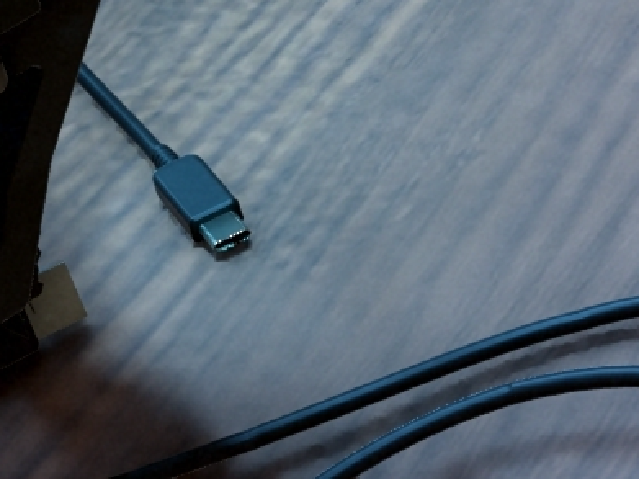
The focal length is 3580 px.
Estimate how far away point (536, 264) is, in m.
0.680
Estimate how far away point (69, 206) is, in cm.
73.5
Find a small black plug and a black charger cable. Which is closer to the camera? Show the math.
Small black plug: pixel (193, 196), depth ≈ 71.5 cm
Black charger cable: pixel (259, 437), depth ≈ 64.8 cm
Comparison: 64.8 < 71.5
Closer to the camera: black charger cable
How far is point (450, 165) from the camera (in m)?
0.712
